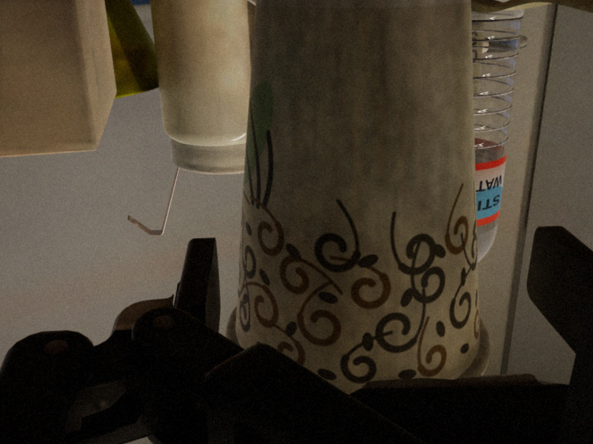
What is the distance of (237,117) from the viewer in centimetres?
36.8

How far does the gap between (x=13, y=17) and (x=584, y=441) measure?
220 millimetres

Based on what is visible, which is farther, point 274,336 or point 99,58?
point 99,58

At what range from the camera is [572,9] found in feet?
5.612

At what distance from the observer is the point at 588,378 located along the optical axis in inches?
2.11

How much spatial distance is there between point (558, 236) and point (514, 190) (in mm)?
1951

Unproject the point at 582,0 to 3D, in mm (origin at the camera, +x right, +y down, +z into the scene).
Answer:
(72, -56, 150)

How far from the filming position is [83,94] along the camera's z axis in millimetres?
223

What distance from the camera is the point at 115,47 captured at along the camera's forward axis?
0.374 m

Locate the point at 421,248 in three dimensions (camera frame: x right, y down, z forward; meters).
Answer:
(0.033, 0.007, 0.156)

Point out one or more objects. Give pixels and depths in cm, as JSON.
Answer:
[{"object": "thin bent brown bar", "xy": [132, 219], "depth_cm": 68.7}]

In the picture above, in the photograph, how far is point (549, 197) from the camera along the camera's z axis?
192.7 centimetres

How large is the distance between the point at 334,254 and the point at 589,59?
1851 mm

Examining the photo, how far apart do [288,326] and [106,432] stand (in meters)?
0.067

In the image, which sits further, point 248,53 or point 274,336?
point 248,53

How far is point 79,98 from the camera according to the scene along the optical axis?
0.223m

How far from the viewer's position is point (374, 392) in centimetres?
9.6

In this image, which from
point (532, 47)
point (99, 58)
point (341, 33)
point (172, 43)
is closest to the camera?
point (341, 33)
